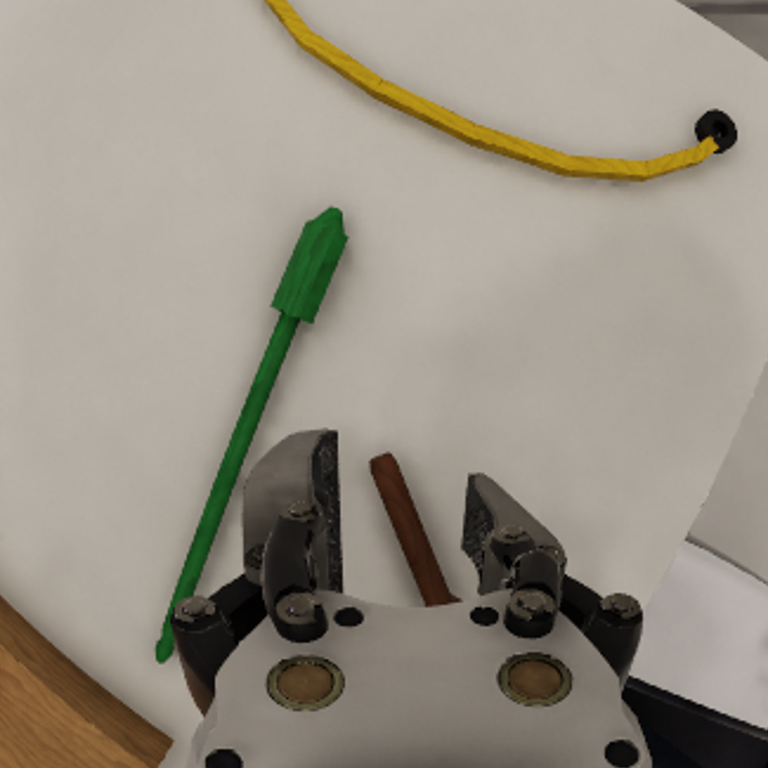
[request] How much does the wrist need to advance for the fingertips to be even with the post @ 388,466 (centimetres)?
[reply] roughly 3.2 cm
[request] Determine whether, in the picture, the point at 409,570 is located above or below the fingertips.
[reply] below
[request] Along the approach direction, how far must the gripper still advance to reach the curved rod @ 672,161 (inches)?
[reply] roughly 3.1 in
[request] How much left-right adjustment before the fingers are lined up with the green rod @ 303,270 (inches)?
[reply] left: 1.4 in
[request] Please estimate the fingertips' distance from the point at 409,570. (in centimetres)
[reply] roughly 6.1 cm
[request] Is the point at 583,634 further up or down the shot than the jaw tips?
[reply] down
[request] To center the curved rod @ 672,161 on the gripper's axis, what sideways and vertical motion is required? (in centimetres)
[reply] right: 12.1 cm, up: 10.8 cm
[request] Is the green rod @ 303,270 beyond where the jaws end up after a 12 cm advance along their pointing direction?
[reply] no
